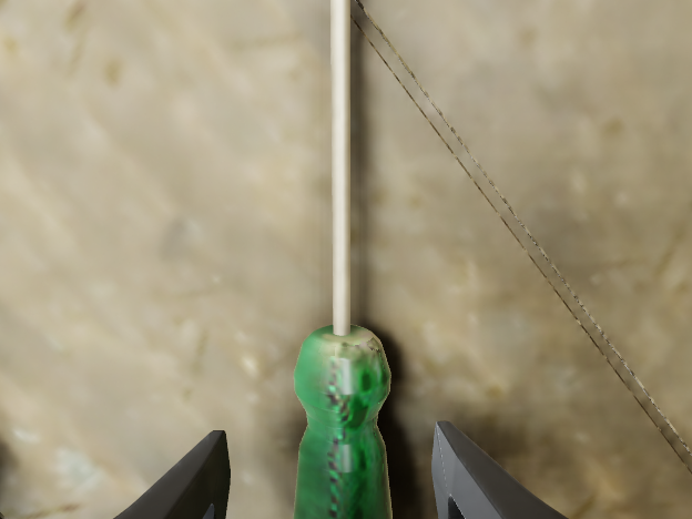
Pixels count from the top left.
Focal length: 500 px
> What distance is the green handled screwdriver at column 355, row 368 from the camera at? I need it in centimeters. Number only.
10.0
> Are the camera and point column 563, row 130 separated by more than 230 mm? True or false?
false
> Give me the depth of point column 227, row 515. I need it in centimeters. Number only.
13.1
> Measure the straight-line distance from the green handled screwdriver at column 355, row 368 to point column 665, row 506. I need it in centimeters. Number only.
9.7
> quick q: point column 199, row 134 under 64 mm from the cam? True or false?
false
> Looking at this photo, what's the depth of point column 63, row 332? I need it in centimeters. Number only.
11.6
